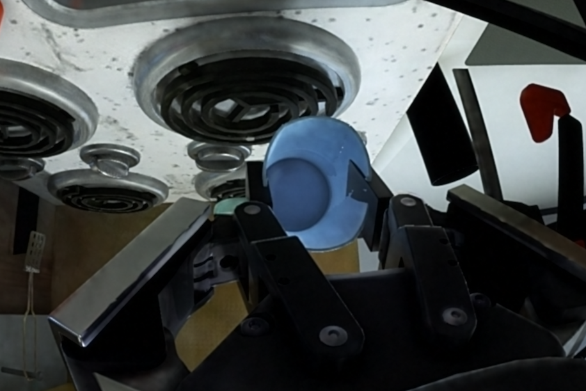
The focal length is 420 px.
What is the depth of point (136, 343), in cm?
7.6
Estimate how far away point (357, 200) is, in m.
0.153
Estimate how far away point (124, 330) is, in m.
0.079
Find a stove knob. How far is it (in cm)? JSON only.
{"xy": [9, 167], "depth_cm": 34.8}
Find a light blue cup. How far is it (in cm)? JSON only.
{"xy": [320, 180], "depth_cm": 20.8}
